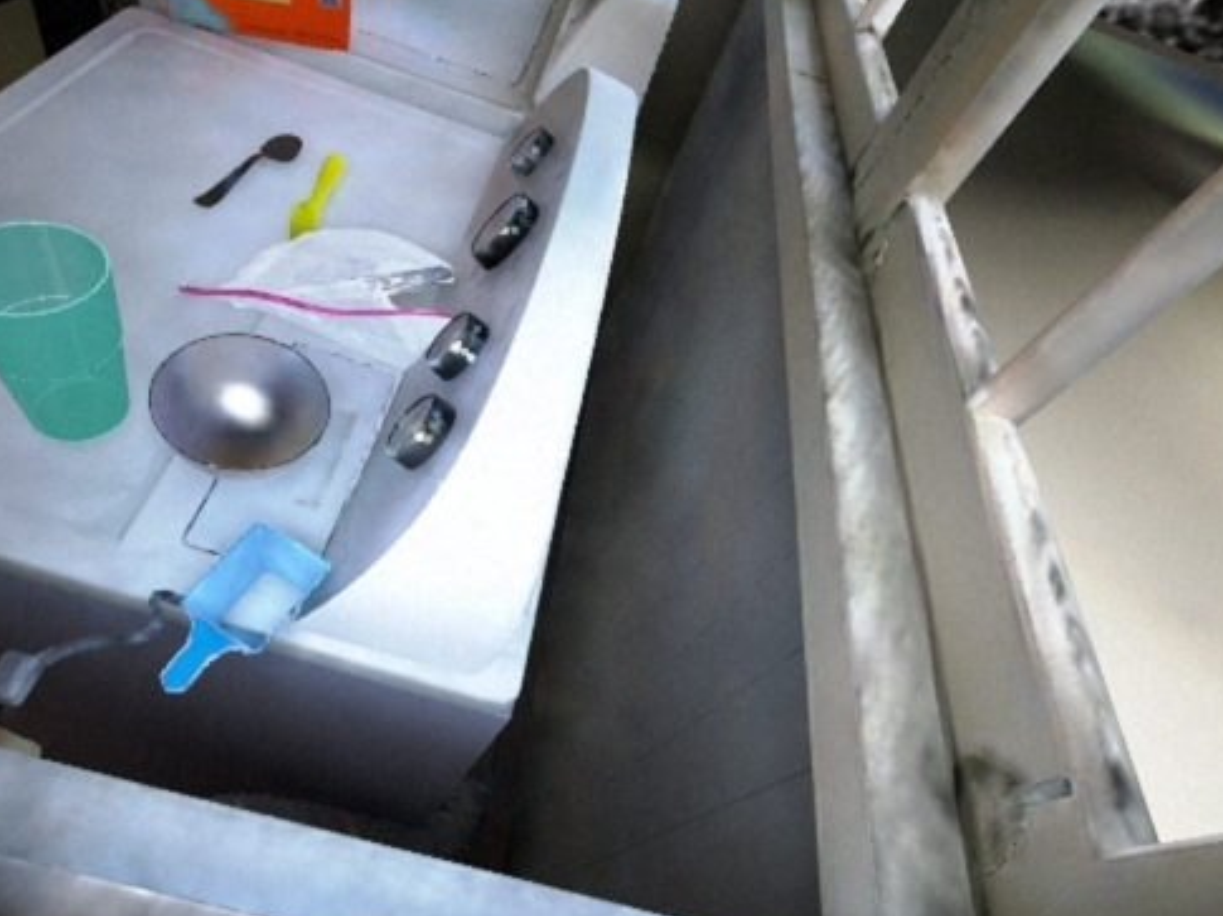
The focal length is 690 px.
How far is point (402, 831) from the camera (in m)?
0.856
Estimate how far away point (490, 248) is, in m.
0.582
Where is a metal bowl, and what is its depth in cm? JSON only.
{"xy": [233, 399], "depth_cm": 55.4}
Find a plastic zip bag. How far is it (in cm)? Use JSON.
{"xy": [313, 286], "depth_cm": 60.9}
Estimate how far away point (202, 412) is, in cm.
54.0
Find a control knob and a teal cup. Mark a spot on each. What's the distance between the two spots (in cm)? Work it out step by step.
Control knob: pixel (419, 447), depth ≈ 44.5 cm
Teal cup: pixel (6, 286), depth ≈ 46.6 cm
Offset across the image ≈ 30.4 cm
Depth offset = 46.6 − 44.5 = 2.1 cm
Straight-line distance = √(offset across the image² + depth offset²) = √(30.4² + 2.1²) = 30.5 cm
